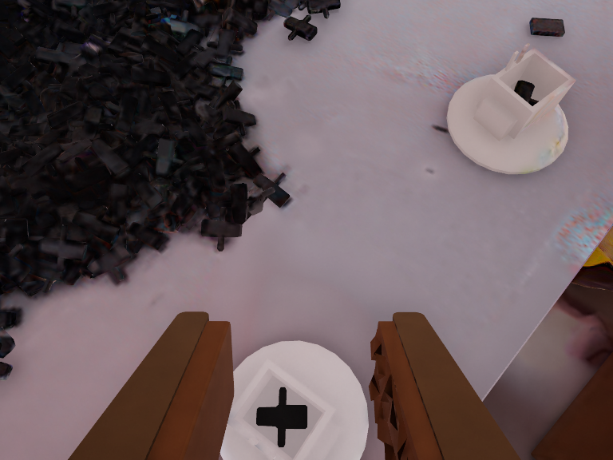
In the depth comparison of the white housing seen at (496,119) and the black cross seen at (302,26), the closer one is the white housing.
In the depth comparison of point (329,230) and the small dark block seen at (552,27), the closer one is point (329,230).
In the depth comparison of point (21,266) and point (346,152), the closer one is point (21,266).
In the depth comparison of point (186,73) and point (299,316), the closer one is point (299,316).
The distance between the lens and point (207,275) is 114 mm.
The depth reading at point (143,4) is 133 mm.
